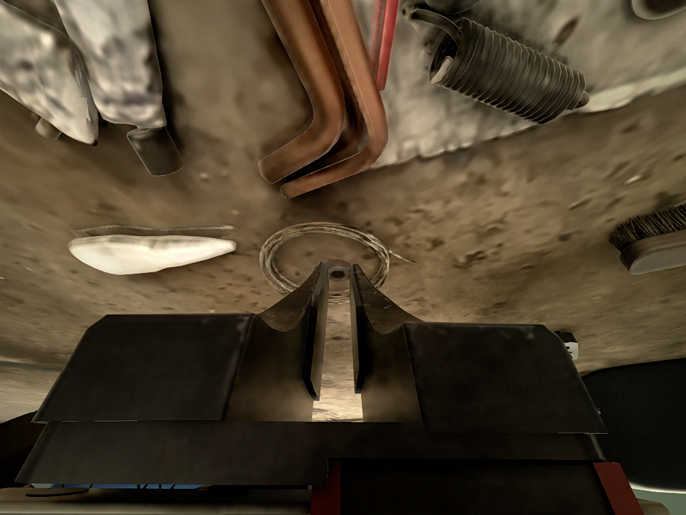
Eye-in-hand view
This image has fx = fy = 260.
Where along the depth axis is the dark coil spring @ (x=540, y=86), counting from the camera?
0.078 metres
What is the Euclidean distance between the large hex key @ (x=366, y=95) and the copper-coloured hex key @ (x=306, y=58)?
0.021 metres
dist the dark coil spring @ (x=540, y=86) to the wooden brush @ (x=668, y=239)?
0.119 metres
